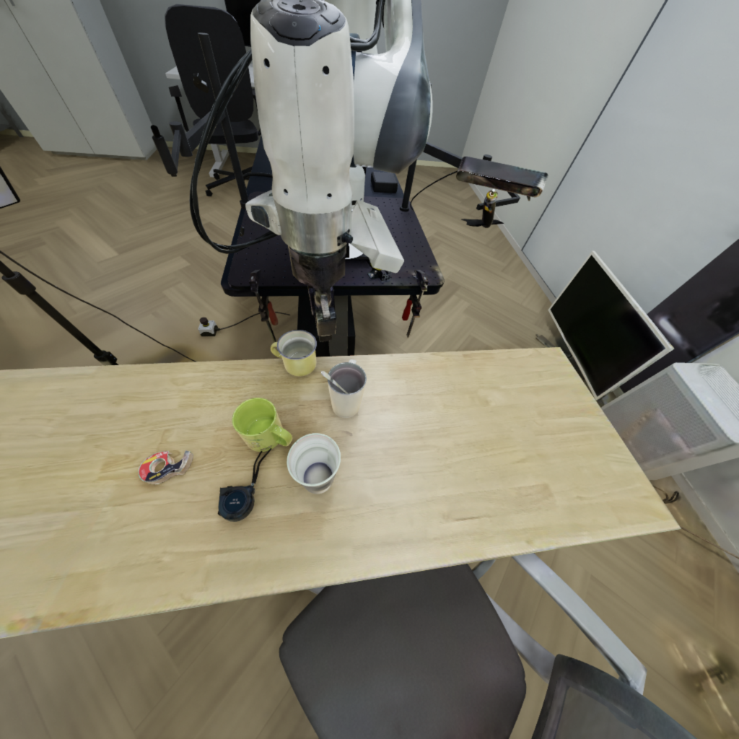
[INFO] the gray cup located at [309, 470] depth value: 0.593 metres
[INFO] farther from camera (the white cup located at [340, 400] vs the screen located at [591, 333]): the screen
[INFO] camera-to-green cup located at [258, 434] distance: 0.540 metres
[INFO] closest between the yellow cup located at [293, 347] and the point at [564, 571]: the yellow cup located at [293, 347]
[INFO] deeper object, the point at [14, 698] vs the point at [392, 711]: the point at [14, 698]
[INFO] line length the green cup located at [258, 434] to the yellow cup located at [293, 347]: 0.283 metres
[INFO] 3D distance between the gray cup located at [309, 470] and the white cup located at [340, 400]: 0.165 metres
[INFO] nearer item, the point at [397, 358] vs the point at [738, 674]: the point at [397, 358]
